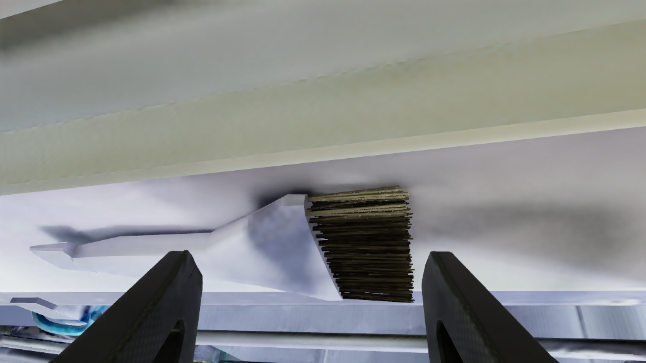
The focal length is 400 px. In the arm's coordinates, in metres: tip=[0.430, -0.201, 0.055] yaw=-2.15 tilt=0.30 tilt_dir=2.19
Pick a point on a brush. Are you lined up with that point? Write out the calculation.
Brush: pixel (277, 247)
Spot straight below the gripper: (324, 174)
Gap right in the image ≈ -0.014 m
Gap up in the image ≈ -0.026 m
Image right, in the arm's axes = (cos(yaw), sin(yaw)) = (cos(-2.15), sin(-2.15)) = (-0.547, -0.837)
Image up, in the arm's axes = (-sin(yaw), cos(yaw)) = (0.837, -0.547)
Move = gap right × image right + gap up × image up = -0.014 × (-0.547, -0.837) + (-0.026) × (0.837, -0.547) = (-0.014, 0.026) m
Goal = tip + move = (0.430, -0.201) + (-0.014, 0.026) = (0.416, -0.175) m
Length of the move = √((-0.014)² + 0.026²) = 0.030 m
Lined up (within 0.02 m)? 0.030 ≥ 0.02, so no
